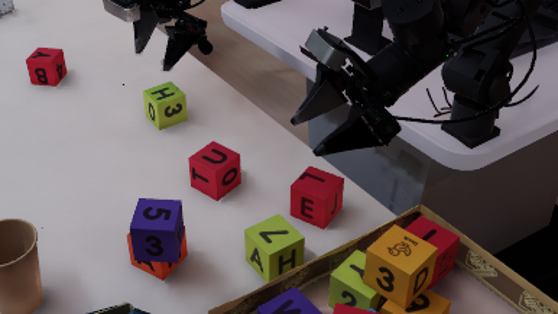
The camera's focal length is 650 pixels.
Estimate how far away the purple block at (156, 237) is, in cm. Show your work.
Real span ~ 6.9 cm
Edge pixels: (155, 261), (158, 200)
Span in pixels = sqrt((158 - 155)**2 + (261 - 200)**2) = 61 px
Distance = focal length * real span / span in pixels = 650 * 6.9 / 61 = 73.5 cm
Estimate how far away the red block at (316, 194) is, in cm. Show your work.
Real span ~ 6.9 cm
Edge pixels: (305, 222), (326, 172)
Span in pixels = sqrt((326 - 305)**2 + (222 - 172)**2) = 54 px
Distance = focal length * real span / span in pixels = 650 * 6.9 / 54 = 83.1 cm
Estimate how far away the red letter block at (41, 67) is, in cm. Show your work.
Real span ~ 7.0 cm
Edge pixels: (27, 67), (66, 67)
Span in pixels = 66 - 27 = 39 px
Distance = focal length * real span / span in pixels = 650 * 7.0 / 39 = 116.7 cm
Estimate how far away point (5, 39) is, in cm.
135.9
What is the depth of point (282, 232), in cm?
75.9
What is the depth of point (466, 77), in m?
0.889
